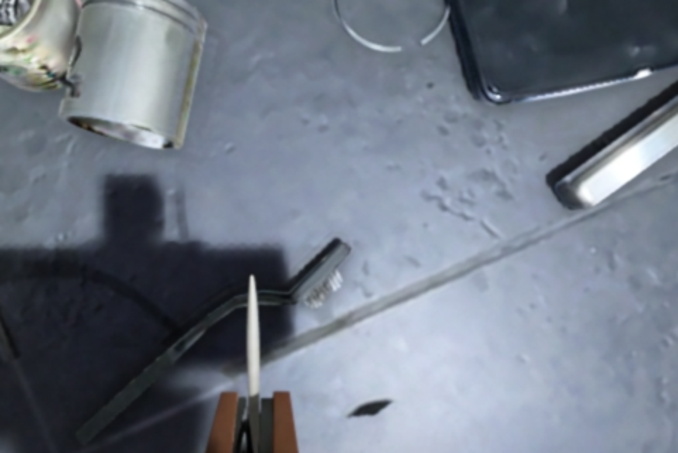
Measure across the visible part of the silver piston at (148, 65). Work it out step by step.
Actual span ≈ 5.7 cm
Edge pixels: (73, 49), (197, 76)
Apparent span = √((197 − 73)² + (76 − 49)²) = 127 px
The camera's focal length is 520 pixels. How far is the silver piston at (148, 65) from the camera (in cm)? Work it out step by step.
Depth = focal length × actual span ÷ apparent span = 520 × 5.7 ÷ 127 = 23.3 cm
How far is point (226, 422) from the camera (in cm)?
11.9
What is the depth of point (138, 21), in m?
0.218
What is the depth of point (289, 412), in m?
0.122
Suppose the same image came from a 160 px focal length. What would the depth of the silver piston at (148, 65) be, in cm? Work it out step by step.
Depth = focal length × actual span ÷ apparent span = 160 × 5.7 ÷ 127 = 7.2 cm
